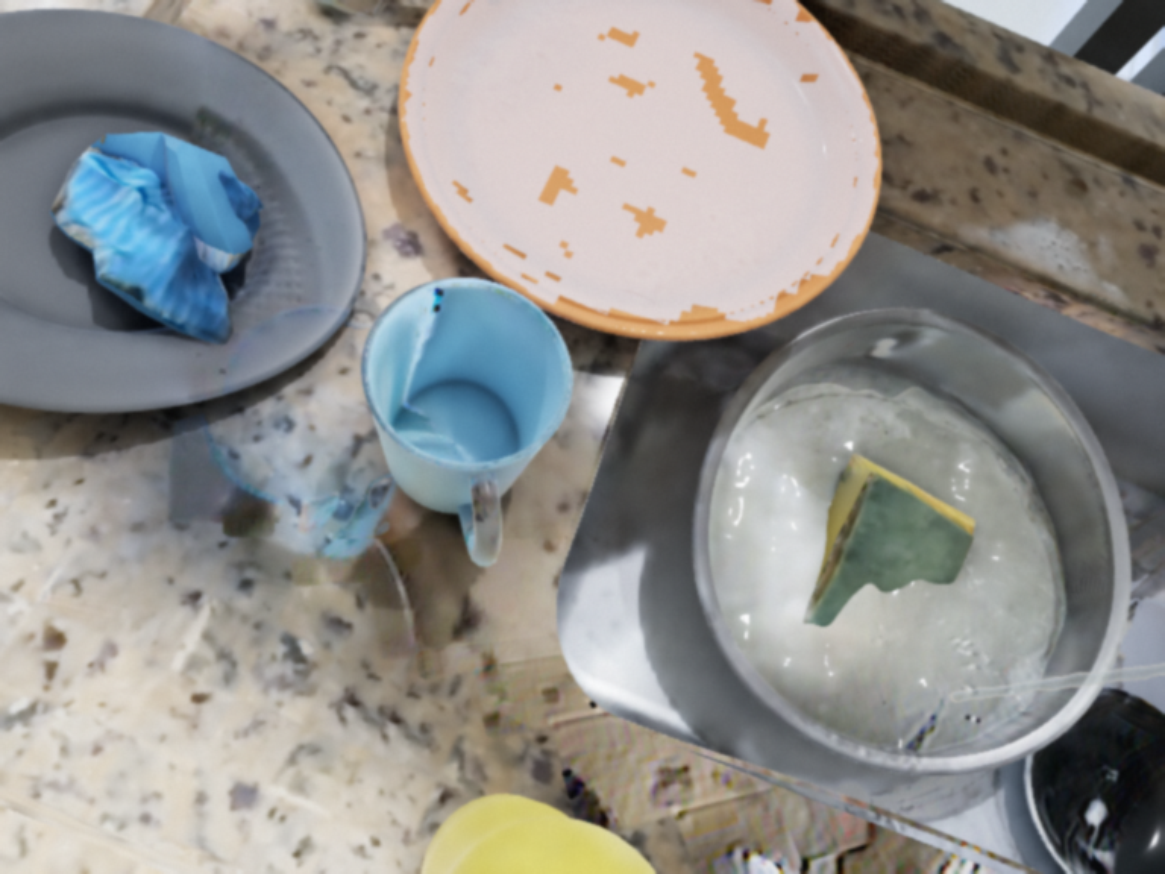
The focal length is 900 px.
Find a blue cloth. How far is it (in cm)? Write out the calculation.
Pixel: (181, 216)
Edges: (65, 180), (238, 262)
Apparent size = sqrt((238 - 65)^2 + (262 - 180)^2) = 191 px
Real size ≈ 7.9 cm
Distance = focal length * real size / apparent size = 900 * 7.9 / 191 = 37.2 cm
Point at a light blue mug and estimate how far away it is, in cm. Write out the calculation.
Pixel: (440, 428)
Edges: (409, 496), (507, 288)
Apparent size = sqrt((507 - 409)^2 + (496 - 288)^2) = 230 px
Real size ≈ 9.6 cm
Distance = focal length * real size / apparent size = 900 * 9.6 / 230 = 37.6 cm
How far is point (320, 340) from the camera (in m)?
0.396
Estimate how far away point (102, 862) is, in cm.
30.7
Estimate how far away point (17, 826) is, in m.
0.306
